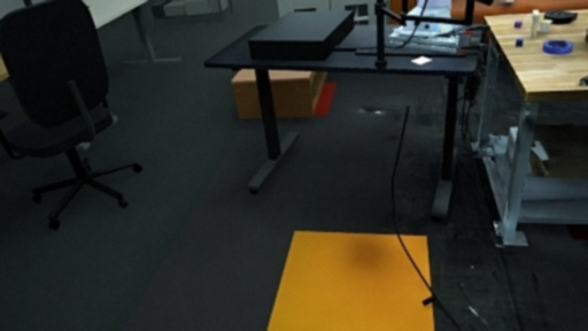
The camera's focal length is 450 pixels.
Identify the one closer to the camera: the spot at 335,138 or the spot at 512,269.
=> the spot at 512,269
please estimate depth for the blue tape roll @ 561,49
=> 1.71 m
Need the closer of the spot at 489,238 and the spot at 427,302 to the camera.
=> the spot at 427,302
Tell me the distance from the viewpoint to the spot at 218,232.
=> 2.23 m
